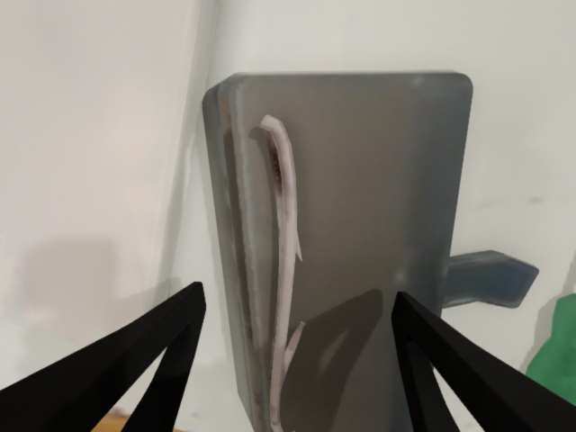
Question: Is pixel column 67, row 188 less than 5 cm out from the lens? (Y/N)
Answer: N.

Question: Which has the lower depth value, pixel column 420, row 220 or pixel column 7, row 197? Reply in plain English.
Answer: It looks like pixel column 420, row 220 is nearer.

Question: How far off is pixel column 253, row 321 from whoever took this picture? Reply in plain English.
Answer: 11.5 cm or so.

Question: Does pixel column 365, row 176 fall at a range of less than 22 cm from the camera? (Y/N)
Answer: Y.

